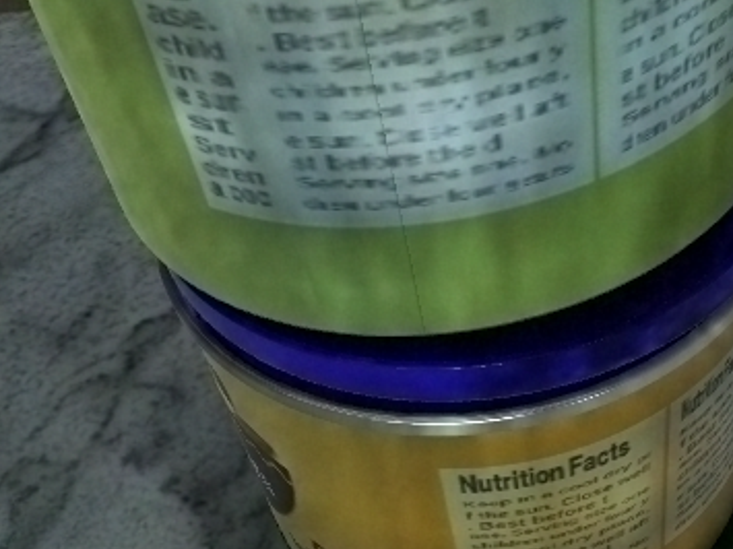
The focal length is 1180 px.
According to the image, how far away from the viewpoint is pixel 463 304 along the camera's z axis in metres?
0.115

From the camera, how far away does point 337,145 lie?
101mm

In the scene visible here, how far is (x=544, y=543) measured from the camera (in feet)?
0.506

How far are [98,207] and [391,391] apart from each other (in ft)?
0.516

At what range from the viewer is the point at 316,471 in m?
0.152

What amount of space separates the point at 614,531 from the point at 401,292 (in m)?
0.061

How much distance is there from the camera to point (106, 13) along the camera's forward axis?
0.100 metres

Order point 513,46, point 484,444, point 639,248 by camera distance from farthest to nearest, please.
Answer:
point 484,444 > point 639,248 > point 513,46

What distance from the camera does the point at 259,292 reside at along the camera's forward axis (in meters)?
0.121

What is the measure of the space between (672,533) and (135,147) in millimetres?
96

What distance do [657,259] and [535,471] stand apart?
35mm

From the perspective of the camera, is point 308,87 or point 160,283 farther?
point 160,283

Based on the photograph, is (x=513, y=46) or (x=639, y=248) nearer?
(x=513, y=46)

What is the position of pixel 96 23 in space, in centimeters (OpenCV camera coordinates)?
(-2.3, -2.2, 10.2)

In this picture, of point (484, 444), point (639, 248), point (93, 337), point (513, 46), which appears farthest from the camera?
point (93, 337)

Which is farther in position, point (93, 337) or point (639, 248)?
point (93, 337)

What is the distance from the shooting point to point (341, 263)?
0.112 meters

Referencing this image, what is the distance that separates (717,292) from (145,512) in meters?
0.122

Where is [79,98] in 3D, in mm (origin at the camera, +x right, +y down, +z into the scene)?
(-29, -18, 119)

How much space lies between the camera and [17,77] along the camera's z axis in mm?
312

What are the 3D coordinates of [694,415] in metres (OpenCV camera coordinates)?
(0.041, 0.018, 0.148)

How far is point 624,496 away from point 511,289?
4.9cm

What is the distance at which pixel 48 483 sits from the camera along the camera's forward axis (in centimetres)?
22.1
